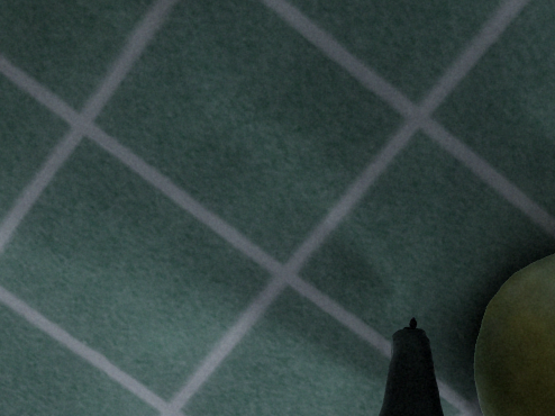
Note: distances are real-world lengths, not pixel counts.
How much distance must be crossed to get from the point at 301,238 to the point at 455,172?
0.101 ft

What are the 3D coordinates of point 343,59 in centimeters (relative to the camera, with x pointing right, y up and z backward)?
(1.2, 2.6, -10.9)

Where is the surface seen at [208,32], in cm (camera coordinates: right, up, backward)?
(-1.2, 3.1, -11.0)

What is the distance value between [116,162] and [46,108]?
0.62 inches

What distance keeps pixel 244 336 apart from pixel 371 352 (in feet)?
0.083

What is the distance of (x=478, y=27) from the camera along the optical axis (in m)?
0.106

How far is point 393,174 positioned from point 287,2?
3.6 centimetres

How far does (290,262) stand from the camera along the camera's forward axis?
0.121 meters

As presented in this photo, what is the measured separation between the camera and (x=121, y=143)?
4.60 inches

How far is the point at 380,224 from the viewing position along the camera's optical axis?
0.117m

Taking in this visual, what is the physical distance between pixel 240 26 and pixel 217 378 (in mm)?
70

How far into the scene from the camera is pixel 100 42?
4.38 inches

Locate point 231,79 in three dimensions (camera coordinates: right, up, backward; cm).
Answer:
(-0.8, 2.3, -11.2)

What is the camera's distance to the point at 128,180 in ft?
0.390

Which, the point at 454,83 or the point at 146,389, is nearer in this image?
the point at 454,83

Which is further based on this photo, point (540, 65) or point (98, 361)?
point (98, 361)

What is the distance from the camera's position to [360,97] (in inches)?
4.38

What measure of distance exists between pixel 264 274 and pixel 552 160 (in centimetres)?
5.7

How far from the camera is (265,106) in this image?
0.113m

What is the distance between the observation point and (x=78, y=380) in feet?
0.433
